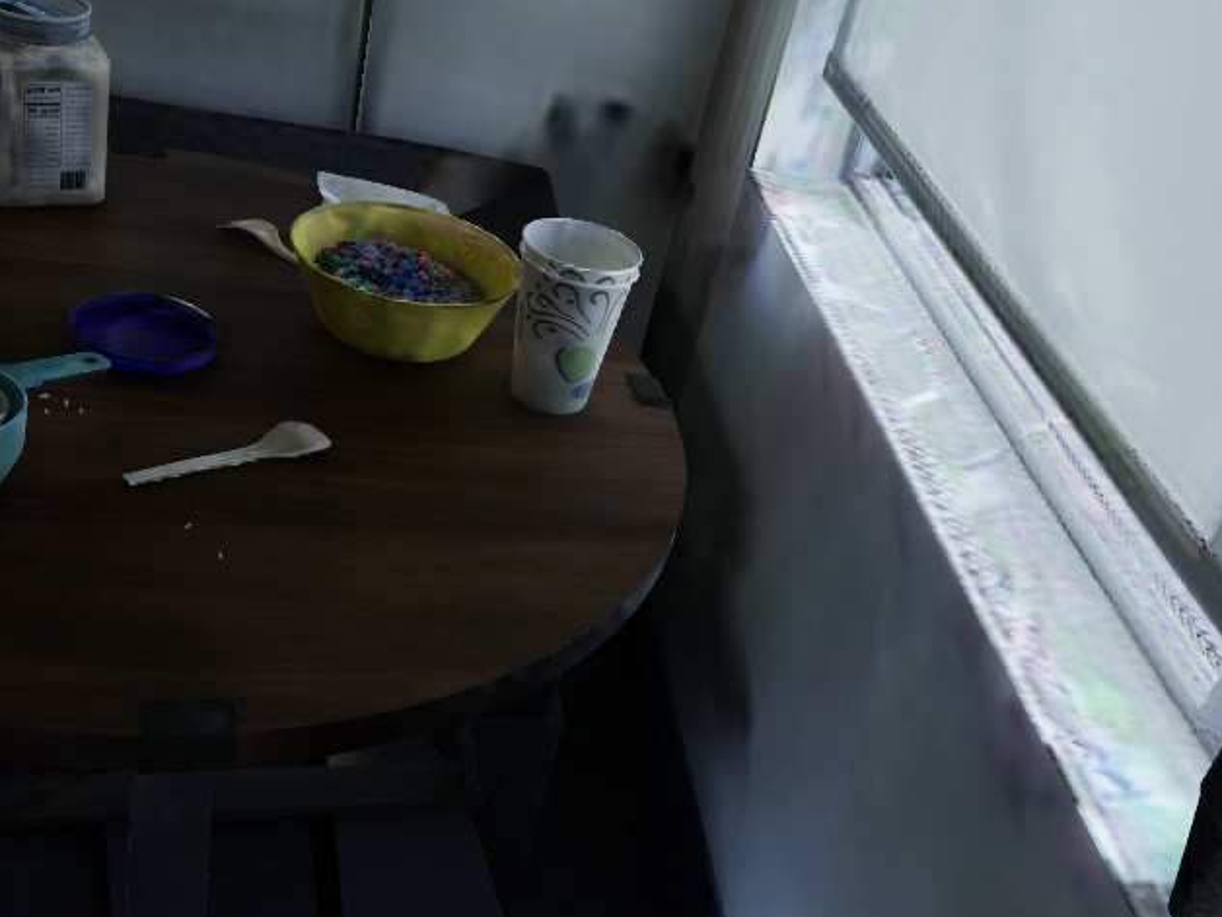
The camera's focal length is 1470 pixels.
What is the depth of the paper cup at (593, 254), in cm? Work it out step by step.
True size: about 8.7 cm
Edges: (521, 236), (639, 266)
Size in the image = sqrt((639 - 521)^2 + (266 - 236)^2) = 122 px
Distance = focal length * true size / size in the image = 1470 * 8.7 / 122 = 104.8 cm
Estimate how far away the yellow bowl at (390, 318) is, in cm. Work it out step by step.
True size: about 15.1 cm
Edges: (300, 265), (505, 299)
Size in the image = sqrt((505 - 300)^2 + (299 - 265)^2) = 208 px
Distance = focal length * true size / size in the image = 1470 * 15.1 / 208 = 106.7 cm
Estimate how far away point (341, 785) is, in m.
1.338
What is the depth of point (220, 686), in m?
0.787
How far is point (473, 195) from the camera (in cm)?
224.7
